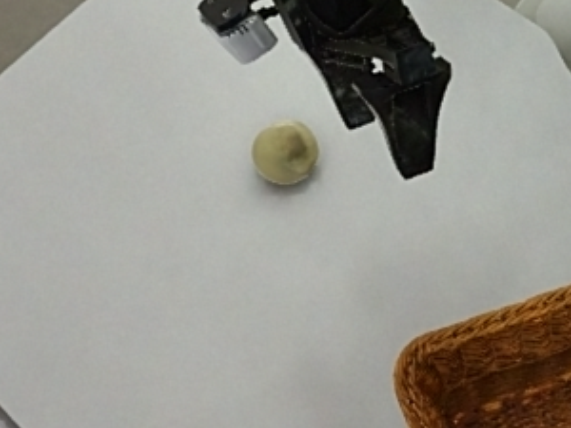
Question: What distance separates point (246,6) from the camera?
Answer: 406 mm

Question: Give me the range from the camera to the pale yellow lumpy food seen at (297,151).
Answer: 689 mm

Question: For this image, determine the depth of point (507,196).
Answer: 686 mm

